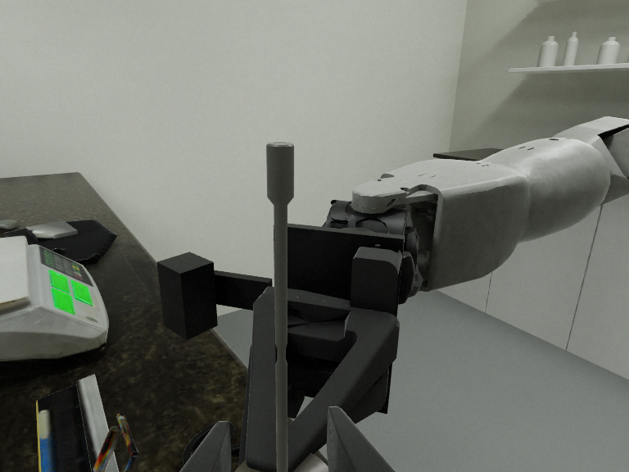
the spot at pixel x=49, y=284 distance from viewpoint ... 0.567 metres
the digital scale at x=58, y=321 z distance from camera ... 0.502 metres
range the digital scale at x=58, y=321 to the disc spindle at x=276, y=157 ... 0.529 metres
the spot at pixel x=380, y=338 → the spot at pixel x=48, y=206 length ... 1.398 metres
